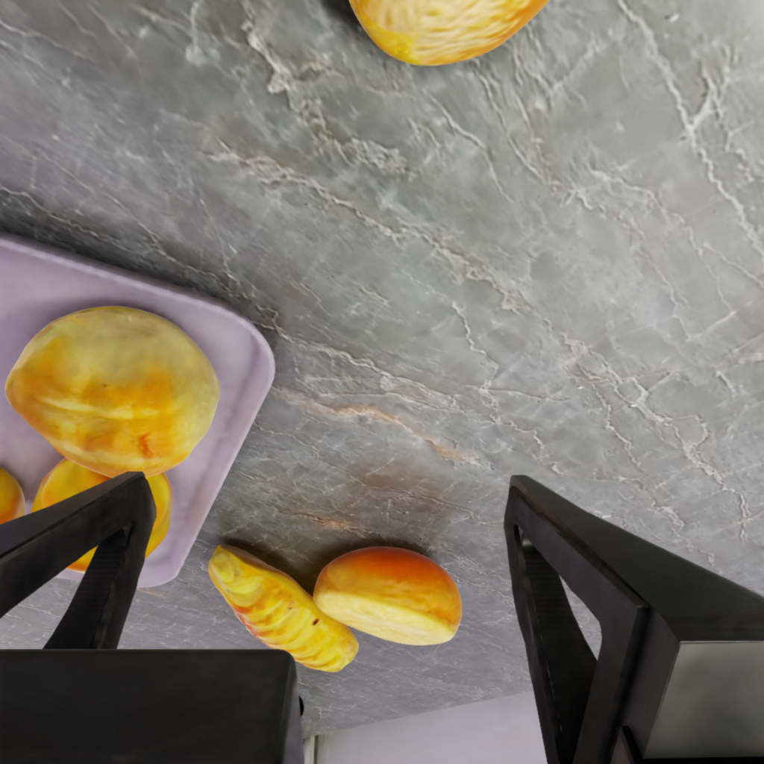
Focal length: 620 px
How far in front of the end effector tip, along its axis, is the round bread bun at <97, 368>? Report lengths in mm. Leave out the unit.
84
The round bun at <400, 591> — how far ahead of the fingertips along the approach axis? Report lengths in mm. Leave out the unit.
149
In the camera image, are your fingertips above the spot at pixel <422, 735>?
yes
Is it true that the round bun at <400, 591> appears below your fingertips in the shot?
yes
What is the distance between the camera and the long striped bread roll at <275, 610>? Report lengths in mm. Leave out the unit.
377
